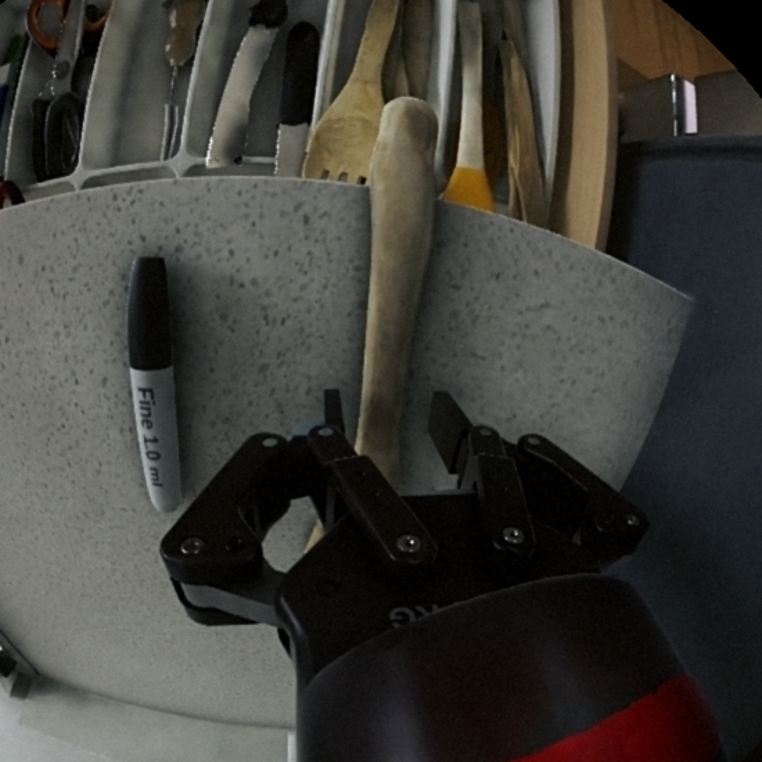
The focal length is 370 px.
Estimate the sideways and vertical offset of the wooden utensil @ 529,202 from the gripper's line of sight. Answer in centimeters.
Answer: right: 13.2, up: 11.9
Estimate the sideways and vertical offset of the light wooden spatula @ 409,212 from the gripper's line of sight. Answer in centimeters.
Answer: right: 0.9, up: 8.8
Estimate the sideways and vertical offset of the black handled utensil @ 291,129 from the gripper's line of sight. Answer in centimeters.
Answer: left: 4.7, up: 16.3
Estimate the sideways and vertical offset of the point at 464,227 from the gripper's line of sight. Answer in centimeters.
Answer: right: 3.8, up: 8.5
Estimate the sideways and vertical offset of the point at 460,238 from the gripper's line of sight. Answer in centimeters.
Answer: right: 3.6, up: 7.9
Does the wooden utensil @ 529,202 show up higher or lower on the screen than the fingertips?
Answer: higher
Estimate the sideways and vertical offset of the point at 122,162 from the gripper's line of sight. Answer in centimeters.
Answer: left: 20.3, up: 16.8
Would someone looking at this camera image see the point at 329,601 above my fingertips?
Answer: no
